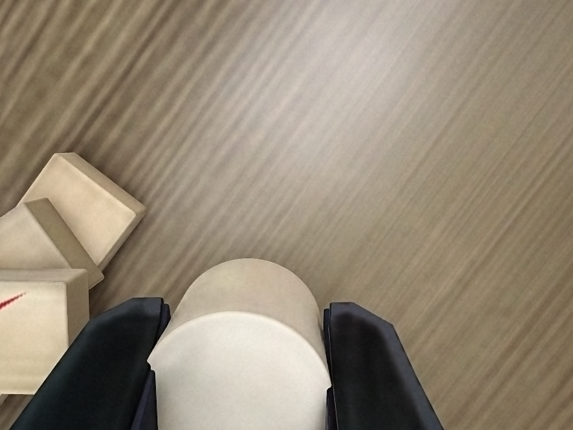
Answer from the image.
[request] Range to point [203, 419]?
[reply] Approximately 0.079 m.
[request] Please estimate how far the light wooden block near [96, 218] lies from point [203, 419].
[reply] Approximately 0.095 m.
[request] Am I right that the light wooden block near [96, 218] is closer to the camera than point [258, 265], or not? (Y/N)
[reply] N.
[request] Estimate depth: point [67, 181].
[reply] Approximately 0.157 m.
[request] Tell me if point [262, 305] is beyond 0.05 m from the camera. (Y/N)
[reply] Y.
